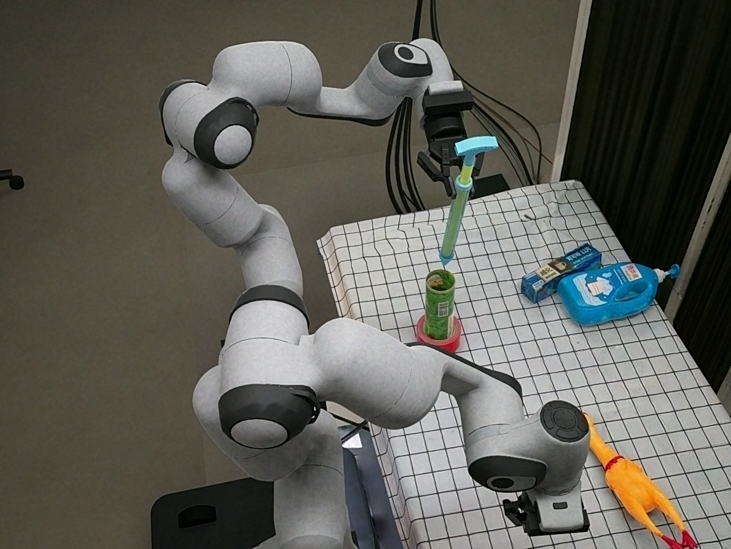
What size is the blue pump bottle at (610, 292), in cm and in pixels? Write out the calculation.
Physical span ≈ 23.3 cm
Edges: (562, 304), (658, 282)
Span in the image = √((658 - 562)² + (304 - 282)²) = 98 px
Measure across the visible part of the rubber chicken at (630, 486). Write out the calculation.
Physical span ≈ 7.0 cm
Edges: (618, 498), (645, 474)
Span in the image = √((645 - 618)² + (498 - 474)²) = 36 px
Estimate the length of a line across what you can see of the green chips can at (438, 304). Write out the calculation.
Physical span ≈ 6.3 cm
Edges: (425, 304), (453, 305)
Span in the image = √((453 - 425)² + (305 - 304)²) = 28 px
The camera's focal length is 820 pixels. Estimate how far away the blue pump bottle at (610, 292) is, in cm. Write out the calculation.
Depth = focal length · physical span / span in the image = 820 · 23.3 / 98 = 195.0 cm
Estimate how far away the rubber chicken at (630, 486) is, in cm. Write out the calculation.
Depth = focal length · physical span / span in the image = 820 · 7.0 / 36 = 159.4 cm
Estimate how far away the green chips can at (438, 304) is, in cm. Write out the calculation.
Depth = focal length · physical span / span in the image = 820 · 6.3 / 28 = 184.5 cm
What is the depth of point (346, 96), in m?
1.596
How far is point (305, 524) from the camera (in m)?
1.188
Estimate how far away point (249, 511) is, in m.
2.231
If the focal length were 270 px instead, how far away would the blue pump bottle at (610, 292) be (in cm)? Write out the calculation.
Depth = focal length · physical span / span in the image = 270 · 23.3 / 98 = 64.2 cm
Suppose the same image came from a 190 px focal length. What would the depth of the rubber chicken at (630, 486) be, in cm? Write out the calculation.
Depth = focal length · physical span / span in the image = 190 · 7.0 / 36 = 36.9 cm
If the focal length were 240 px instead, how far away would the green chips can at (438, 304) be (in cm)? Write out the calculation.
Depth = focal length · physical span / span in the image = 240 · 6.3 / 28 = 54.0 cm
